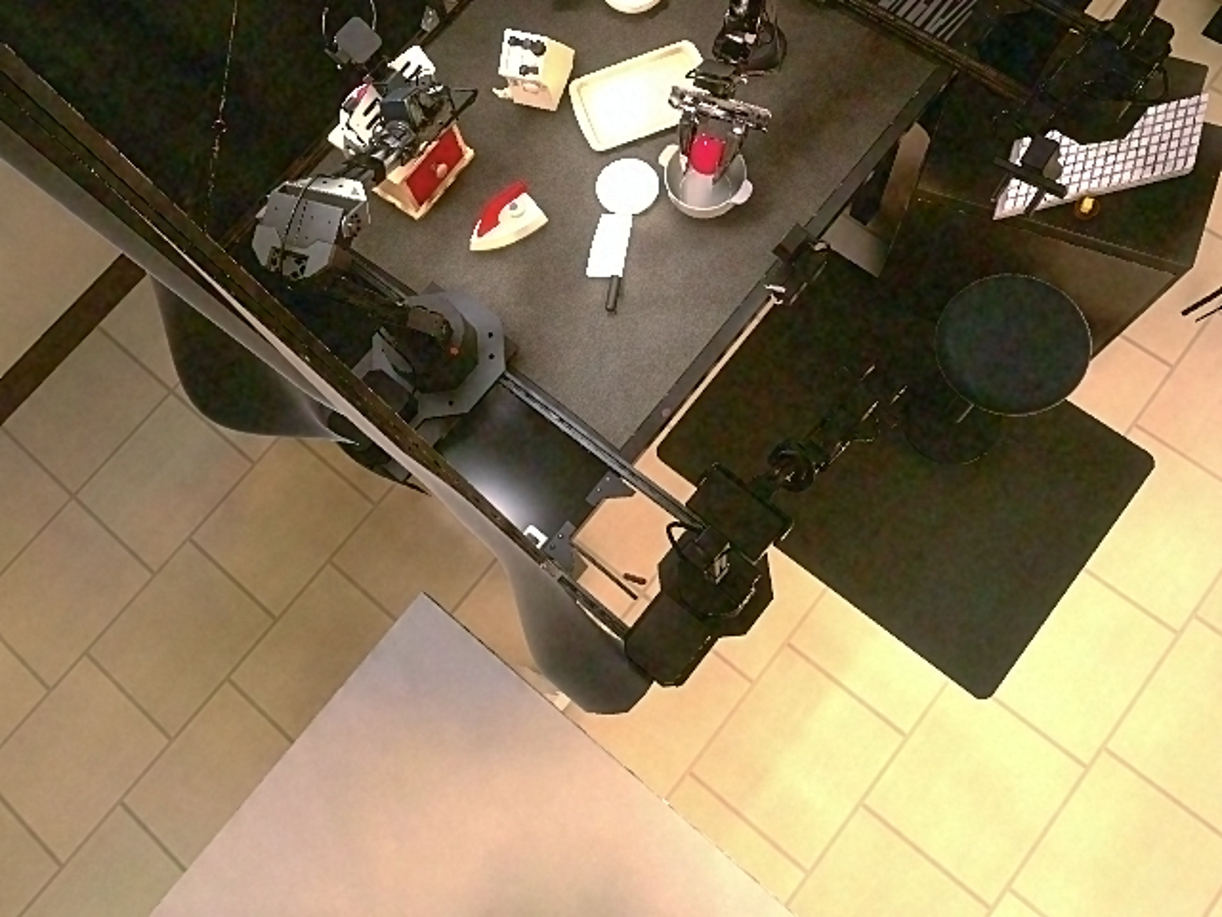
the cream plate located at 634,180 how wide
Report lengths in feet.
0.3
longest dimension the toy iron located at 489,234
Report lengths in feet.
0.4
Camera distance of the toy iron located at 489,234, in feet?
4.7
